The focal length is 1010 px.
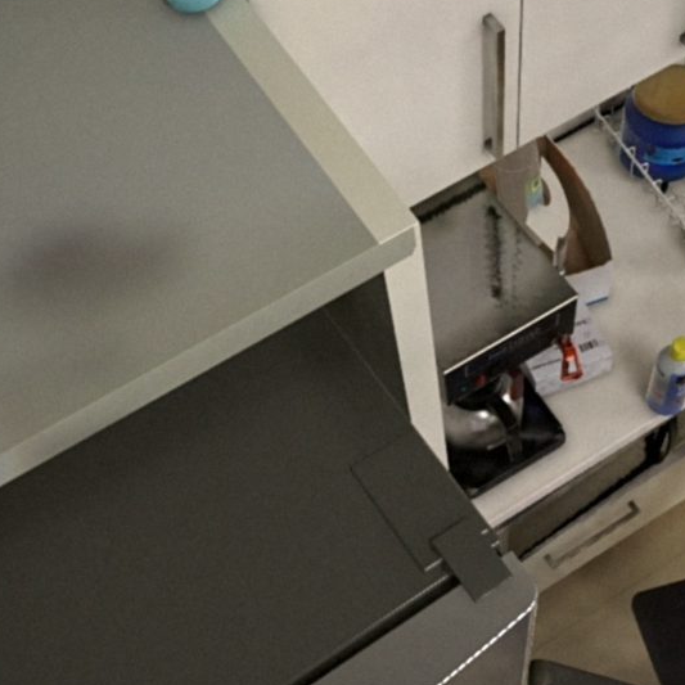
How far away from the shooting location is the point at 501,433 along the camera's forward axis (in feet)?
5.516

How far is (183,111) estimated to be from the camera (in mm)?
980

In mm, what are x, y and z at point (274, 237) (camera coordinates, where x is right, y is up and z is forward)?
(-59, 92, 891)

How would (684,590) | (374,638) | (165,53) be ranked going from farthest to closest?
1. (684,590)
2. (165,53)
3. (374,638)

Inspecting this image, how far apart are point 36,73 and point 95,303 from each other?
29.2cm

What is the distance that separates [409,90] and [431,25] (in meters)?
0.092

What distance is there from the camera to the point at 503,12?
49.16 inches

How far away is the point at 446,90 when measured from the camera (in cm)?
130.5

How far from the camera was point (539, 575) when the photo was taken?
2.247m

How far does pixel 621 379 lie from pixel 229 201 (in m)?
1.078

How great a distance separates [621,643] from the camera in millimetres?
2383

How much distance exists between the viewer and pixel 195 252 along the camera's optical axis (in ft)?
2.935

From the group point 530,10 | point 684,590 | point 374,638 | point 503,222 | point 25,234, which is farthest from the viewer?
point 684,590

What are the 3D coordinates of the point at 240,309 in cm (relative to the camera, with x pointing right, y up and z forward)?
(-8.5, 2.8, 85.8)

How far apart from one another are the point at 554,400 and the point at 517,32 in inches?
28.38

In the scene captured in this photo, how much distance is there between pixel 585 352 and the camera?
1.758 meters

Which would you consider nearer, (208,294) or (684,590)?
(208,294)

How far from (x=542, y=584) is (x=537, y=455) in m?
0.729

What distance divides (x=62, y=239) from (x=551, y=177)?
1.195 m

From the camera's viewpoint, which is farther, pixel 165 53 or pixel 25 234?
pixel 165 53

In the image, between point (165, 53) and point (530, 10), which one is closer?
point (165, 53)

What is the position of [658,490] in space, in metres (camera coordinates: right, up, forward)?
(0.715, -0.334, 2.240)

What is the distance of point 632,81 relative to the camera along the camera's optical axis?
59.34 inches
